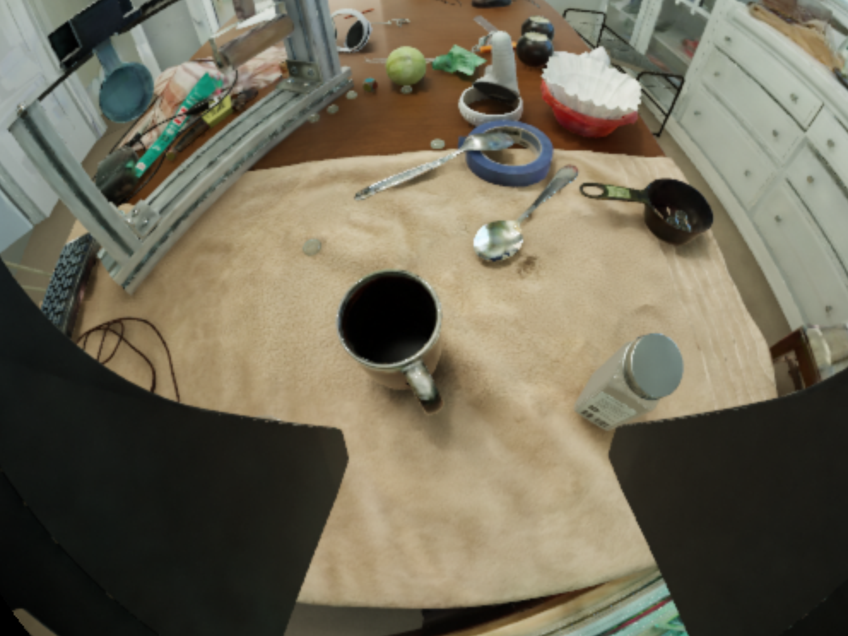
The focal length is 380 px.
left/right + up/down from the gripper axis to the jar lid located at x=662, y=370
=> 0.12 m to the right, then 0.05 m down
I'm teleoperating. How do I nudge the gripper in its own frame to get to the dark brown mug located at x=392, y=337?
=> 0.07 m to the left, then 0.08 m down, then 0.22 m forward
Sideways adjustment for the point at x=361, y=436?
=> 0.09 m to the left
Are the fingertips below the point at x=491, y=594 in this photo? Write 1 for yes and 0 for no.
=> 0
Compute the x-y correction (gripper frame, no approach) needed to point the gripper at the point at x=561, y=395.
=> 0.08 m to the right, then 0.12 m down
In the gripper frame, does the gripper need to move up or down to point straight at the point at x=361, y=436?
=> down
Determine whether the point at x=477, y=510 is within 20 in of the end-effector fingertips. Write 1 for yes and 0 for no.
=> 1
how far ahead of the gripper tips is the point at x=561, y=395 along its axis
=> 0.19 m
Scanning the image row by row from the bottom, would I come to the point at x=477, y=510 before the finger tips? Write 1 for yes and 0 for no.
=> 1
